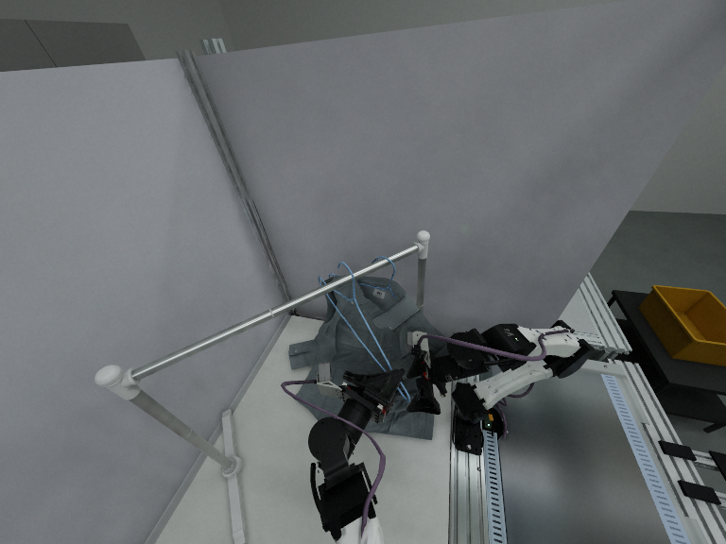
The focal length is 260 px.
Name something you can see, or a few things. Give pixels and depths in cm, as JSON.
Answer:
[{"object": "silver clothes rack", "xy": [131, 389], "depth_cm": 42.0}, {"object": "yellow crate", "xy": [675, 322], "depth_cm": 123.4}]

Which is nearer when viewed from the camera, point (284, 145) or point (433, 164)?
point (433, 164)

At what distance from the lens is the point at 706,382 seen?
1.152 meters

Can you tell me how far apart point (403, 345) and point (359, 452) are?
0.348 m

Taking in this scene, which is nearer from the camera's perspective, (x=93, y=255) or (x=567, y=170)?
(x=93, y=255)

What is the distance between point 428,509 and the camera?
656 millimetres

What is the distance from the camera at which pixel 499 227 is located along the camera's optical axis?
27.64 inches

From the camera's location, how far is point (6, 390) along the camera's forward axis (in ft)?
1.357

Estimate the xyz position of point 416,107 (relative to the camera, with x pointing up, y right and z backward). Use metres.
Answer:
(0.367, 0.119, -0.572)

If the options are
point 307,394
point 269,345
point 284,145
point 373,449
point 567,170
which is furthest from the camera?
point 269,345

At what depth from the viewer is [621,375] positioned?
86.0 cm

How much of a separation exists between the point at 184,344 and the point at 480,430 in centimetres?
88.6

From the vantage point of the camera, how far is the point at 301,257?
0.990 meters

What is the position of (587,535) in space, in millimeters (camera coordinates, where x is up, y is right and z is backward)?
(-614, 524, -599)

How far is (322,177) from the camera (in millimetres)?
744

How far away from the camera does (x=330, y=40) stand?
535 mm

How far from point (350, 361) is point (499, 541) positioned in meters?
0.599

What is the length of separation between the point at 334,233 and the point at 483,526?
0.882 m
